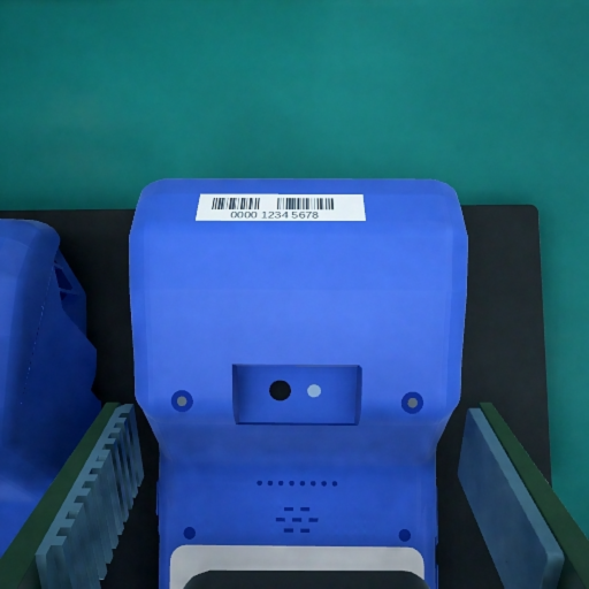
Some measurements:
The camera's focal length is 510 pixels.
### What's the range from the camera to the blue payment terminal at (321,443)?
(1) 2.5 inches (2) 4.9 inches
2

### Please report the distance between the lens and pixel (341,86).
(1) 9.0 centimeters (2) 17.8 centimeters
2

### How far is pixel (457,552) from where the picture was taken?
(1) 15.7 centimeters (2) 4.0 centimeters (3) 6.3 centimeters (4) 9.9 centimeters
1

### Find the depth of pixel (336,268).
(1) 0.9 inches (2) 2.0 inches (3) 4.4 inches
3

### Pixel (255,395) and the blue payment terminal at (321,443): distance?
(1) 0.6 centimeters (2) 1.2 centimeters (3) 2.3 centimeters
3

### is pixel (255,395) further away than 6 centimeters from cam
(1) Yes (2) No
1

